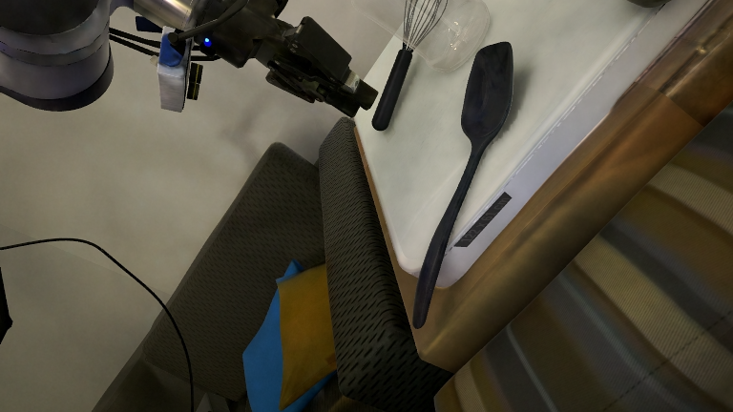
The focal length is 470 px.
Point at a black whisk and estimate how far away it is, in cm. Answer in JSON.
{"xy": [390, 102], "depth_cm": 63.8}
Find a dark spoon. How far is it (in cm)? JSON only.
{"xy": [477, 125], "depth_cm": 41.5}
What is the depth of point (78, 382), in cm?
146.7
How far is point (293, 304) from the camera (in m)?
0.875
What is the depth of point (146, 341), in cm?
119.8
